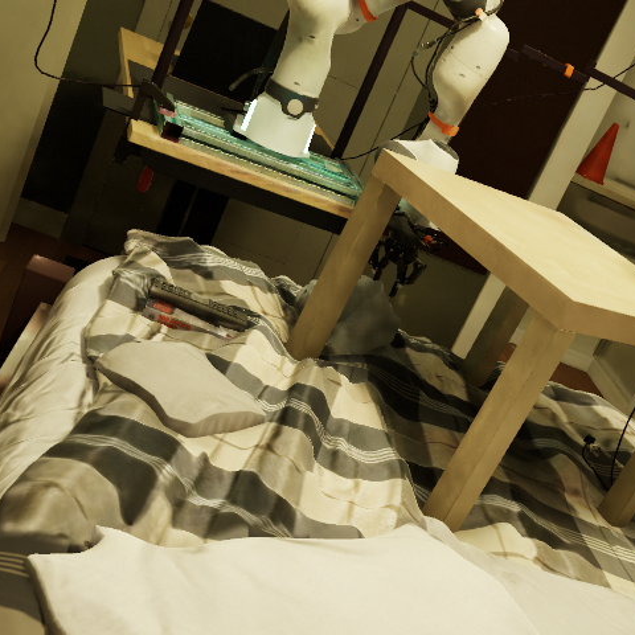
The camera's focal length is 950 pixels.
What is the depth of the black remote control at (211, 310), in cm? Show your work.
Physical size ~ 18.1 cm
Edge pixels: (149, 286), (247, 324)
Apparent size = sqrt((247 - 149)**2 + (324 - 286)**2) = 105 px
Distance = focal length * physical size / apparent size = 950 * 18.1 / 105 = 163.8 cm
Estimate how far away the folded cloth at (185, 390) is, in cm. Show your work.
Physical size ~ 21.0 cm
Edge pixels: (127, 342), (235, 431)
Apparent size = sqrt((235 - 127)**2 + (431 - 342)**2) = 140 px
Distance = focal length * physical size / apparent size = 950 * 21.0 / 140 = 142.5 cm
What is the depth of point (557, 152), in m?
3.688
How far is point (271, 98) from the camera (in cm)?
209.9
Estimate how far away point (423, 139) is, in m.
2.147
